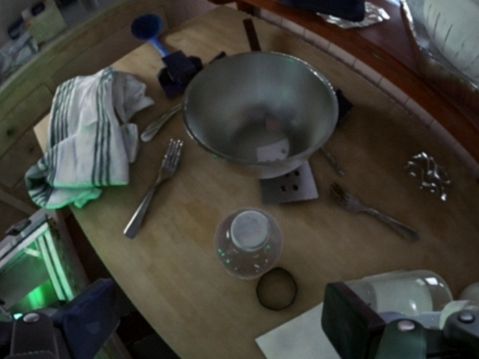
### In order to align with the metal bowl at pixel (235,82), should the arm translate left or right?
right

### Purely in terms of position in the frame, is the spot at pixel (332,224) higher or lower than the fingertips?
higher

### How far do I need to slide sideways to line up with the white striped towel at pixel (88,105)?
left 0.259m

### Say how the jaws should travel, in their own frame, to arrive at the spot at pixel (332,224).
right 0.164m; down 0.019m; forward 0.268m

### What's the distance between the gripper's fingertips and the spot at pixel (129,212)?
roughly 0.330m

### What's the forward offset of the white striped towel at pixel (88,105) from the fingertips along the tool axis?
roughly 0.301m

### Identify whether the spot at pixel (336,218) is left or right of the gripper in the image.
right

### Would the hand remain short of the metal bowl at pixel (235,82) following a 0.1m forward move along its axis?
yes

